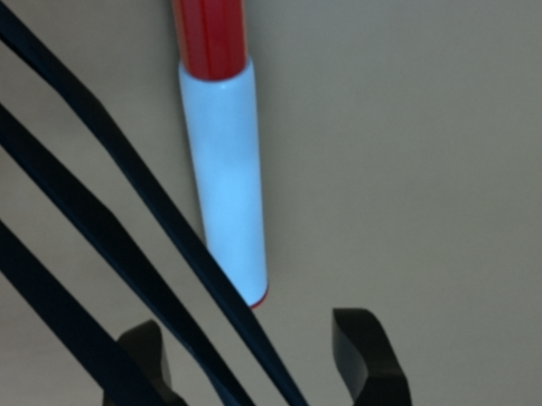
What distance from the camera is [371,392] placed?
0.327 feet

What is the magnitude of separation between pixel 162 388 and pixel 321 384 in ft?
0.746

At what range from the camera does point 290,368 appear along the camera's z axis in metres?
0.294

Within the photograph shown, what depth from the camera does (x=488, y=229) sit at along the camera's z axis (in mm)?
234

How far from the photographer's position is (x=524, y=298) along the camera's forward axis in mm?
287

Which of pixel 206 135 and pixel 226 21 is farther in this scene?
pixel 206 135

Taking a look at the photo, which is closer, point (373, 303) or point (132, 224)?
point (132, 224)

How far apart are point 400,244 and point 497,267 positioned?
5.9 centimetres

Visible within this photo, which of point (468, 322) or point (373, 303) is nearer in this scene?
point (373, 303)

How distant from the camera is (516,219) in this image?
232 millimetres

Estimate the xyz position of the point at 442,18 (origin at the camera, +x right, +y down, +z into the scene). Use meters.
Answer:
(0.044, -0.048, 0.153)

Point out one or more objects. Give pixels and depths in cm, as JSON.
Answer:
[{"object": "red-capped white marker", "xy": [241, 237], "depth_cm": 17.6}]

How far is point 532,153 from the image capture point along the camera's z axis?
0.664 ft

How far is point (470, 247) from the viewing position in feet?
0.793

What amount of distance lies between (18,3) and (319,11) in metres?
0.067

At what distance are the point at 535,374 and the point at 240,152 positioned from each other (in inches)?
12.16

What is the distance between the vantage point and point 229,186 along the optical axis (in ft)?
0.520

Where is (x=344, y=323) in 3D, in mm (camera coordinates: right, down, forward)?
(15, 25, 122)
